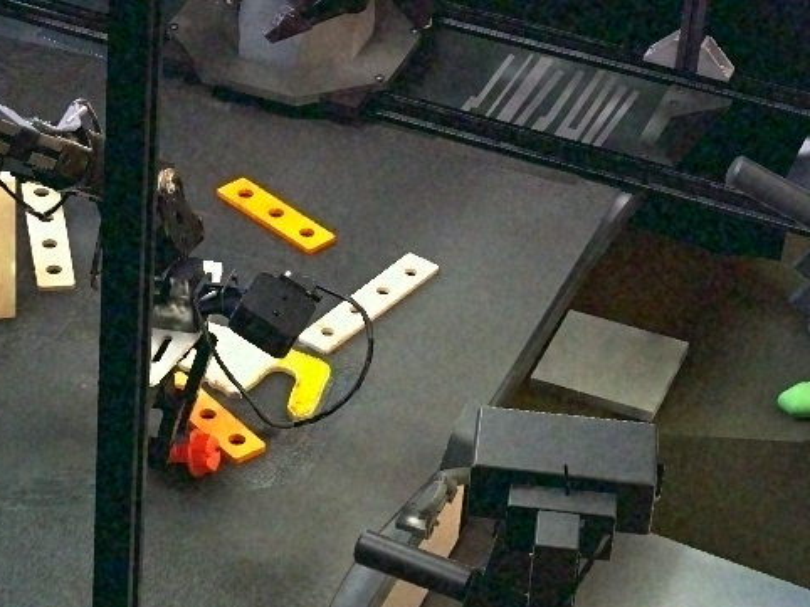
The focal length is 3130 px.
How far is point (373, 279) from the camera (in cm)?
246.0
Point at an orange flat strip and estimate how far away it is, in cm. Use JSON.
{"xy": [281, 224], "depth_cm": 251.4}
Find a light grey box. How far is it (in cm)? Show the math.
Position in the image: (619, 358)
Endpoints: (547, 347), (671, 383)
Span in the image = sqrt((671 - 547)^2 + (383 - 347)^2) = 129 px
True span: about 11.2 cm
Depth = focal length * true span / span in the image = 3130 * 11.2 / 129 = 271.8 cm
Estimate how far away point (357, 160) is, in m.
2.605
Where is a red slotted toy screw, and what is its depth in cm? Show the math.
Position in the image: (197, 461)
Endpoints: (176, 444), (218, 462)
Span in the image = sqrt((218 - 176)^2 + (462 - 444)^2) = 46 px
True span: about 3.4 cm
Depth = focal length * true span / span in the image = 3130 * 3.4 / 46 = 231.3 cm
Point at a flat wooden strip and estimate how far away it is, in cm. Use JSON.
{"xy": [41, 234], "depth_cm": 248.4}
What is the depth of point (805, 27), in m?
2.711
